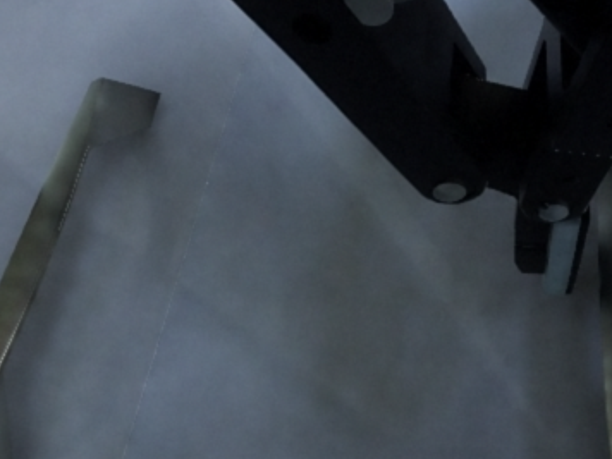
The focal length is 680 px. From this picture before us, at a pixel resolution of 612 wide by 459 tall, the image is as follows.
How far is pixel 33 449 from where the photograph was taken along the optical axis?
242 mm

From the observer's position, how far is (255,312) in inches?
8.93

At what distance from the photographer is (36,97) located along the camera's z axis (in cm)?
36.6

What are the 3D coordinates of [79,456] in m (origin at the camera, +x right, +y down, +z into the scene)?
(-0.067, 0.072, 0.230)

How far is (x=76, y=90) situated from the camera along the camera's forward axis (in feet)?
1.159

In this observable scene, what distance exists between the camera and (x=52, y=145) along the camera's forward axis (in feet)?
1.105

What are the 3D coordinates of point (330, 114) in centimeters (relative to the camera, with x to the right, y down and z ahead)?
(1.2, -4.2, 26.1)

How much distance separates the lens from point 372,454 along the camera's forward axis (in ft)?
0.586

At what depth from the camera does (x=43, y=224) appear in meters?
0.257

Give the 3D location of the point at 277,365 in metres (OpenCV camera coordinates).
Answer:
(-0.006, 0.042, 0.211)

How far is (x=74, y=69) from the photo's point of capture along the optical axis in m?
0.364

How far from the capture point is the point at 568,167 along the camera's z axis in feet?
0.336
